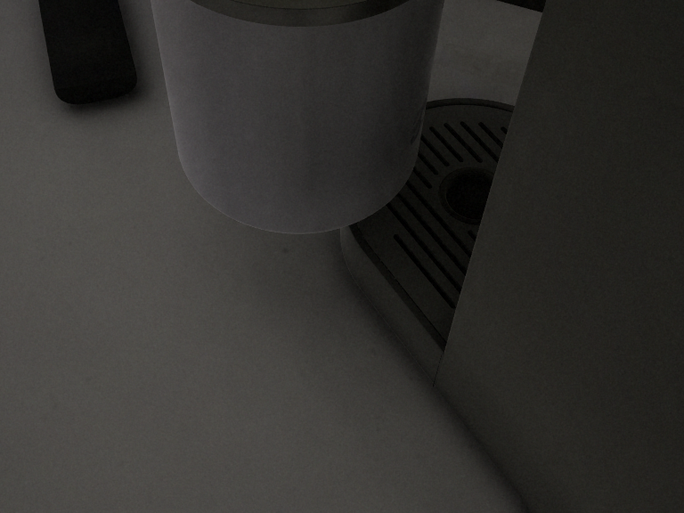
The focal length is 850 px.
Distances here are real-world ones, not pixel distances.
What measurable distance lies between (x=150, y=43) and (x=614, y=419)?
0.992 feet

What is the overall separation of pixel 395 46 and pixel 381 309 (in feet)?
0.418

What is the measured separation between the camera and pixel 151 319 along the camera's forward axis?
13.10 inches

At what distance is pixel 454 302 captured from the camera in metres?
0.309

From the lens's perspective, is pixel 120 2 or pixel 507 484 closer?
pixel 507 484

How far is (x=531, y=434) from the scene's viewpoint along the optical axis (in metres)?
0.264

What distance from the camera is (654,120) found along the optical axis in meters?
0.160

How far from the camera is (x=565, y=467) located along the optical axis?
0.255 metres

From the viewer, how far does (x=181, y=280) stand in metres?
0.343

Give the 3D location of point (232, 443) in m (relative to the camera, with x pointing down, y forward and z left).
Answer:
(0.067, 0.305, 0.040)

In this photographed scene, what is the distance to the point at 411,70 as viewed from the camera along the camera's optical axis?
245mm

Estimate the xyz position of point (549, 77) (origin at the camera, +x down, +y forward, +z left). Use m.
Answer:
(-0.038, 0.180, -0.044)

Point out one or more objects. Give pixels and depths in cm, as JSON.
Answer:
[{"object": "white mug", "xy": [327, 77], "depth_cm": 22.7}, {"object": "black remote control", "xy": [106, 61], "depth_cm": 39.4}]

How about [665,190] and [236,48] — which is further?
[236,48]

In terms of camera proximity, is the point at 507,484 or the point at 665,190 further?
the point at 507,484

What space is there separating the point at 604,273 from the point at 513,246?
0.033 meters

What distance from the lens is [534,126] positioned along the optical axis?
192mm

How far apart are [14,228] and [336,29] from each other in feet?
0.662
